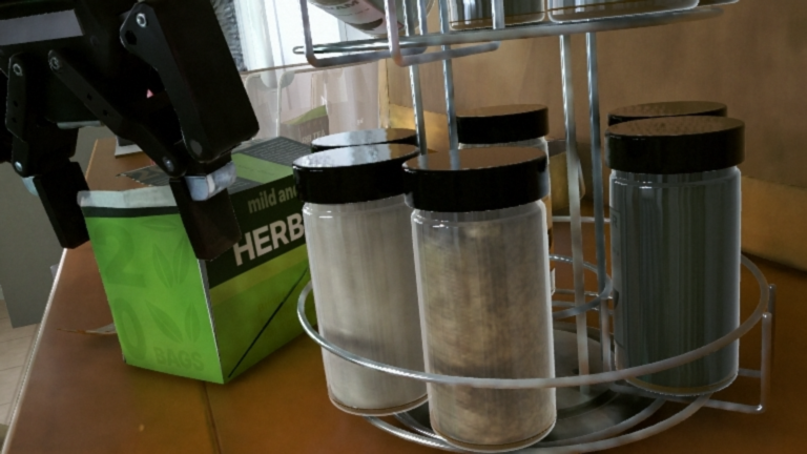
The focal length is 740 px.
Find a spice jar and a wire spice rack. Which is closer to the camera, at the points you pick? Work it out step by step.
Spice jar: pixel (676, 206), depth ≈ 23.5 cm
Wire spice rack: pixel (615, 407), depth ≈ 26.9 cm
Depths: 23.5 < 26.9
Closer to the camera: spice jar
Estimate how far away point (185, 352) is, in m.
0.343
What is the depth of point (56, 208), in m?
0.344
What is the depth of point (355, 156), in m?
0.255
